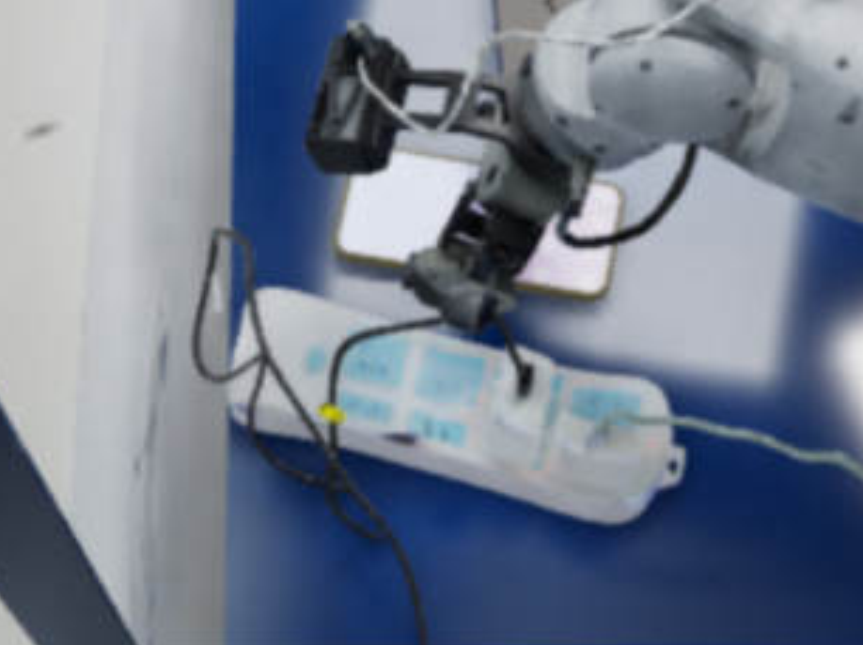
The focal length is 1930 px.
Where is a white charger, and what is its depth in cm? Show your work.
Pixel: (585, 457)
Edges: (554, 445), (637, 464)
Span in the image = √((637 - 554)² + (464 - 445)²) = 85 px
Physical span ≈ 4.2 cm
Depth = focal length · physical span / span in the image = 1930 · 4.2 / 85 = 95.4 cm
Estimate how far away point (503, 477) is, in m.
1.026
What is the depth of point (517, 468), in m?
1.023
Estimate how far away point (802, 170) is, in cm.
85.9
